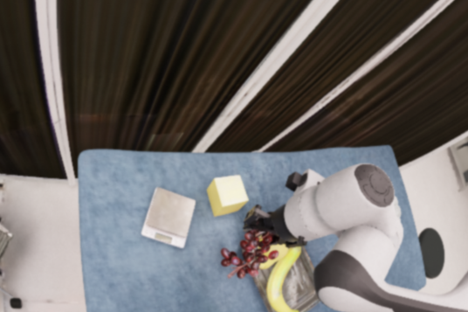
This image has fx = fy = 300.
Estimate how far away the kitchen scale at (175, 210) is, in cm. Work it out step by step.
Actual size: about 10.5 cm
Opposite edges: (147, 210), (190, 224)
Apparent size = sqrt((190 - 147)^2 + (224 - 210)^2) = 45 px
Distance from the camera = focal length * actual size / apparent size = 300 * 10.5 / 45 = 70.0 cm
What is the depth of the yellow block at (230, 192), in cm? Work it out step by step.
Actual size: about 9.0 cm
Opposite edges: (209, 199), (244, 189)
Apparent size = sqrt((244 - 209)^2 + (199 - 189)^2) = 36 px
Distance from the camera = focal length * actual size / apparent size = 300 * 9.0 / 36 = 75.0 cm
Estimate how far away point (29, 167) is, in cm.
102.2
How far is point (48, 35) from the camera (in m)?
0.47
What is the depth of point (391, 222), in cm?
35.9
